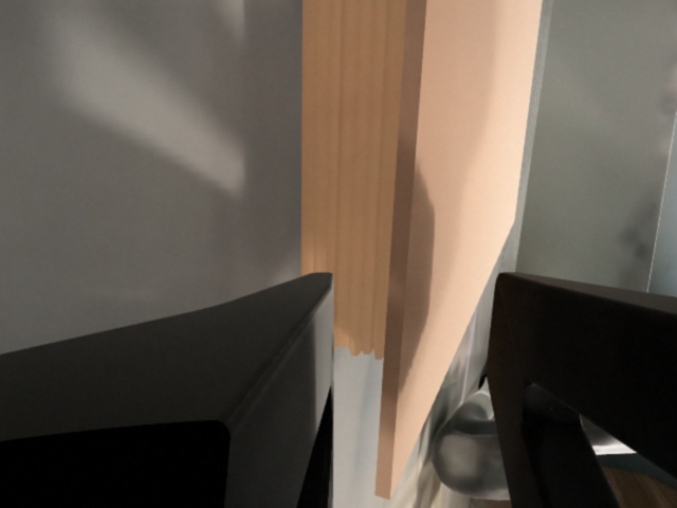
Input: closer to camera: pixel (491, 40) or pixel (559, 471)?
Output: pixel (559, 471)
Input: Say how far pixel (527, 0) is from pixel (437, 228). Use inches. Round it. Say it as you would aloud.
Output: three inches
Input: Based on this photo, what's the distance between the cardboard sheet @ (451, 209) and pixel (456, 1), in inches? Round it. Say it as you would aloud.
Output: one inch
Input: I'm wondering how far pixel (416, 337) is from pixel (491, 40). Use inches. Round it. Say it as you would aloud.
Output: two inches
